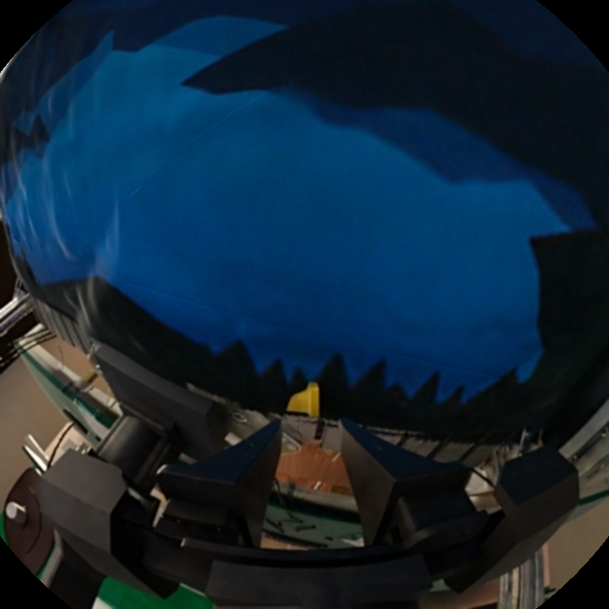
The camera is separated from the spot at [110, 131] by 0.120 metres.
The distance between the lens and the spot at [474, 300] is 0.127 metres.
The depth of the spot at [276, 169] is 0.117 metres.
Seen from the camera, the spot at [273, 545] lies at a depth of 0.736 metres.
